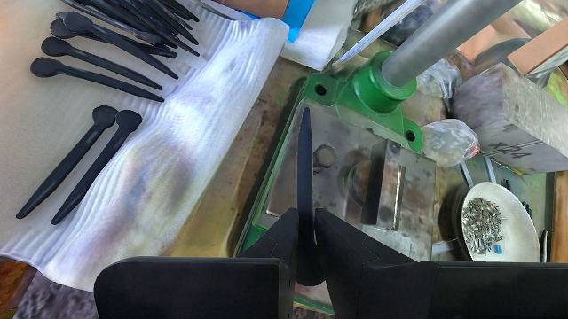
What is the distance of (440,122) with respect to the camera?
26.0cm

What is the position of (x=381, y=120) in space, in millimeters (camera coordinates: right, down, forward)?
(103, -41, 219)

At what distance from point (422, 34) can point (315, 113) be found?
0.102 meters

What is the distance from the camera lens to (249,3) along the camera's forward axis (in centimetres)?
23.5

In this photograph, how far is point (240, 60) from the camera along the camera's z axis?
0.629ft

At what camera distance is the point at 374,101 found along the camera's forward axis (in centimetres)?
21.5

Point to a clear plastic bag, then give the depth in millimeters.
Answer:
(447, 143), 250 millimeters

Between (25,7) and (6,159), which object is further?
(25,7)

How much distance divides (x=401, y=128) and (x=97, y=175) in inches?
11.12

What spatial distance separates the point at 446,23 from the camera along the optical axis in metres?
0.147

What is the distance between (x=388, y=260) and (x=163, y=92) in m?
0.221

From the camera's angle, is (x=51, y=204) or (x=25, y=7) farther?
(x=25, y=7)

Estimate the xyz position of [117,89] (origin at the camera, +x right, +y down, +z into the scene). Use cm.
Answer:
(-15.1, -6.3, 18.8)

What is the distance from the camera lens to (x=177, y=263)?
31mm

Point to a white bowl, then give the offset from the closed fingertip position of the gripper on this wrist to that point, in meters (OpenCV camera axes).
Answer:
(520, 239), offset (0.288, 0.071, 0.157)

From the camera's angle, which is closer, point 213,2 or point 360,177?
point 360,177

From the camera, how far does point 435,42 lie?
0.519 ft

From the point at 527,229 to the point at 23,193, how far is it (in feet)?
1.671

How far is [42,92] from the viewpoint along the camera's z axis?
0.170 m

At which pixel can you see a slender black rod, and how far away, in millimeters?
(102, 116), 174 millimeters
